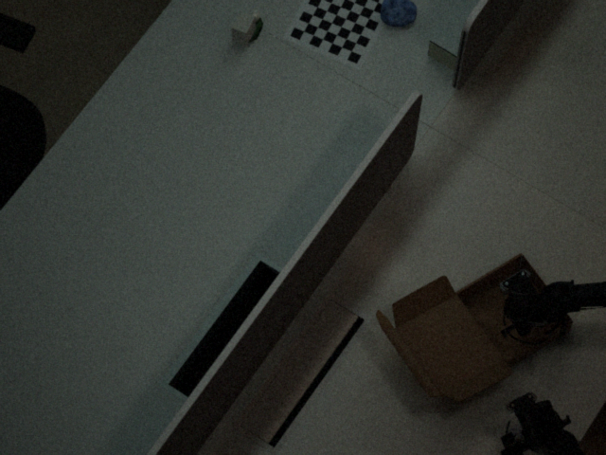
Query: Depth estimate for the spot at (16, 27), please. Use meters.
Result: 4.94
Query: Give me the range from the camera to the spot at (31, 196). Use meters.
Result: 4.68
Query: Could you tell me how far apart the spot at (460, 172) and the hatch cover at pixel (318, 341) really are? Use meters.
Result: 0.56
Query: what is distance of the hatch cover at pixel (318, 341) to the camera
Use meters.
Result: 4.53
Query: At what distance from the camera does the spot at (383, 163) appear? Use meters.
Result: 4.47
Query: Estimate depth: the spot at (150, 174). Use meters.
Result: 4.71
